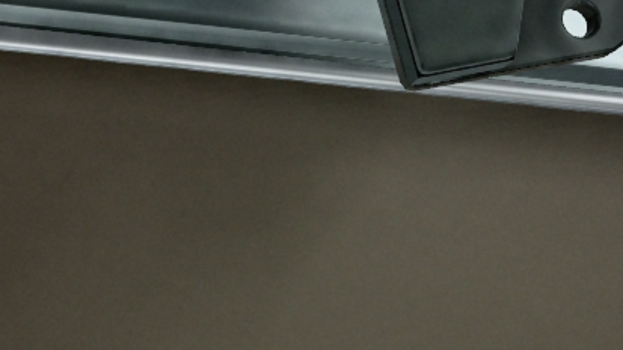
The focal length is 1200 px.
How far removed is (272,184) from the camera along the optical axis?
9.10 inches

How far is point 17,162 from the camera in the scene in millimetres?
227

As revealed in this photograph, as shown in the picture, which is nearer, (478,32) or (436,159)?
(478,32)

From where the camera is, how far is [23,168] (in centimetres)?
22.7

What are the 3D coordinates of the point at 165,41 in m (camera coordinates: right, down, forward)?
(-0.028, -0.025, 0.227)

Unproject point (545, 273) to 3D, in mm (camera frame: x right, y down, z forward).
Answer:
(46, 19, 234)

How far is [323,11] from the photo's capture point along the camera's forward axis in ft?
0.75

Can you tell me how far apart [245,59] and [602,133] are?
7.6 centimetres

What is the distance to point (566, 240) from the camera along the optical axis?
23.6cm

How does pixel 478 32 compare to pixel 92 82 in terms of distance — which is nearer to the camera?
pixel 478 32

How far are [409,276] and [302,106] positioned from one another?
39 millimetres

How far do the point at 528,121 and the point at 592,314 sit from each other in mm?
40

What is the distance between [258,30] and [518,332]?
0.08 metres

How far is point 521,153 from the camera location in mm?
237

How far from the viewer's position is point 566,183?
237 mm

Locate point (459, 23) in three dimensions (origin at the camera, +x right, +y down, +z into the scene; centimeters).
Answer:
(2.0, -2.0, 15.9)

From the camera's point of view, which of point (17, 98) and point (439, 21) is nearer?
point (439, 21)

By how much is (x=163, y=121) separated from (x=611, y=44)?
0.09m

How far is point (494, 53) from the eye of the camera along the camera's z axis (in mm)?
159

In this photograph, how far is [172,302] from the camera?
0.743 ft

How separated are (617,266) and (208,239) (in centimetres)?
8.0
